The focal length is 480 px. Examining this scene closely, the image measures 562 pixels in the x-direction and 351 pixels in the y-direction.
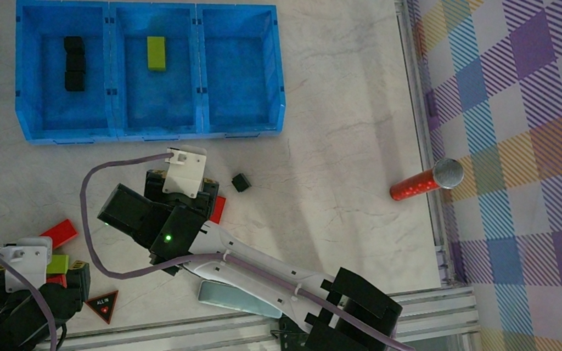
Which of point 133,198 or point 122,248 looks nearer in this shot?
point 133,198

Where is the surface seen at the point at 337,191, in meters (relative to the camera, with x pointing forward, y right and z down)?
(0.985, 0.116, 0.032)

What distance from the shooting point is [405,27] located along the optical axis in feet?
3.812

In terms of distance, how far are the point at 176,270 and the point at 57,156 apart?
43.6 centimetres

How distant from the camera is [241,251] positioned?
556mm

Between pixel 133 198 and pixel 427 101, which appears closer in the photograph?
pixel 133 198

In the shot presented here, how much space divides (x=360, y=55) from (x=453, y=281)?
0.533 meters

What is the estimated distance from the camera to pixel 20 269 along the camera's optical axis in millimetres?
678

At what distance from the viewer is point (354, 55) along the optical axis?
105.3 cm

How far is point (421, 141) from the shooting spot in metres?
1.101

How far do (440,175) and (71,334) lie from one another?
2.308 ft

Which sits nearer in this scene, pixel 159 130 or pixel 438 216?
pixel 159 130

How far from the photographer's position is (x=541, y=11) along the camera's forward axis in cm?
76.4

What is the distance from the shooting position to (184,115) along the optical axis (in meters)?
0.950

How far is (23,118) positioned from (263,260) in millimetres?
519

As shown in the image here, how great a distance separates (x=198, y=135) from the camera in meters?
0.903

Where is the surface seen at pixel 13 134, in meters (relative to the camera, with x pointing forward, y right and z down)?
(0.885, -0.493, -0.077)
